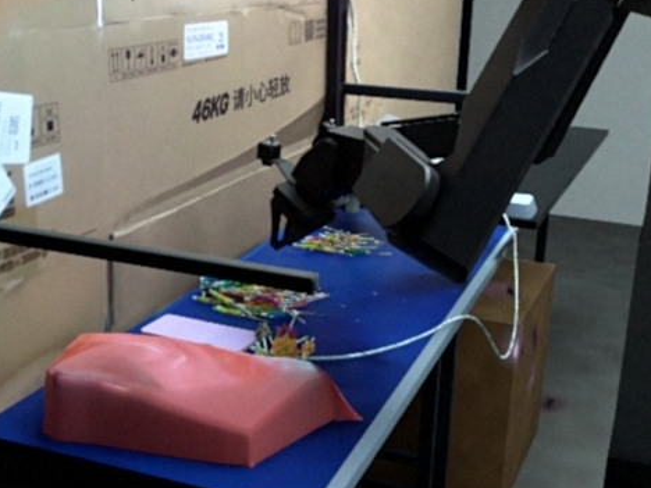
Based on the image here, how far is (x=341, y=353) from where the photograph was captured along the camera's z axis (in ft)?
4.484

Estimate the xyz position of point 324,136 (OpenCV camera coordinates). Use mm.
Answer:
(0, -140, 1337)

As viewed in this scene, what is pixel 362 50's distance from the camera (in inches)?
90.03

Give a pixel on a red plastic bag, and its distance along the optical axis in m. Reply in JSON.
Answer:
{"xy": [114, 389], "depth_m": 1.084}

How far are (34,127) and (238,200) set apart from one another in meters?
0.570

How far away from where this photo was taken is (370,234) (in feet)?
6.286

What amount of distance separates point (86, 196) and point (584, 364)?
2.285 metres

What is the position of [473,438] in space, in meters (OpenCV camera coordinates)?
(0.342, 0.450, 2.323)

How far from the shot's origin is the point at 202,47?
1533 millimetres

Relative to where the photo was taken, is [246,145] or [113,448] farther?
[246,145]

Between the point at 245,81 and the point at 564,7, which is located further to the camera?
the point at 245,81

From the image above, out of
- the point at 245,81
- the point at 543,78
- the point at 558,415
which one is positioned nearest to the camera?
the point at 543,78

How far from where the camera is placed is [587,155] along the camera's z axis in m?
2.700

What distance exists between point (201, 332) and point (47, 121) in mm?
368

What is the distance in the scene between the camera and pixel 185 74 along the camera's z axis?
1494mm

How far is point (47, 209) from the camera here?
121.2cm

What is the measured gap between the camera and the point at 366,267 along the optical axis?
172.4 centimetres

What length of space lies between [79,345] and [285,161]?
1.369 feet
